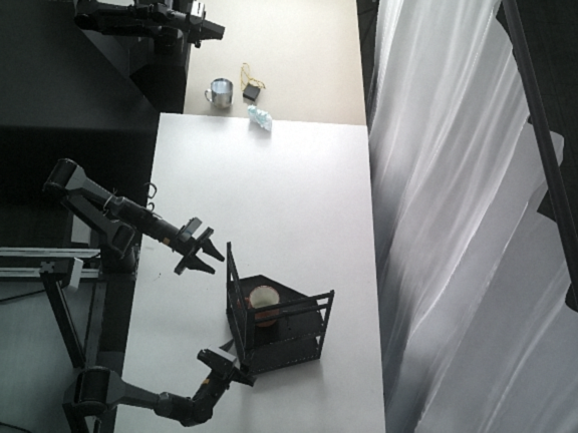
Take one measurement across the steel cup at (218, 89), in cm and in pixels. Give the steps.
Actual span ≈ 10.7 cm
Endpoints: (218, 78), (218, 107)
Span in the image = 107 - 78 = 29 px
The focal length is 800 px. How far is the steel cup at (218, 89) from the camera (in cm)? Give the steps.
Depth = focal length * actual span / span in the image = 800 * 10.7 / 29 = 295.2 cm
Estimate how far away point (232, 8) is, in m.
3.212
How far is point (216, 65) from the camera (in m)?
3.014
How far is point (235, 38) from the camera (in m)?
3.115
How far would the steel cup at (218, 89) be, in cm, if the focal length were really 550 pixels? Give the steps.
Depth = focal length * actual span / span in the image = 550 * 10.7 / 29 = 202.9 cm
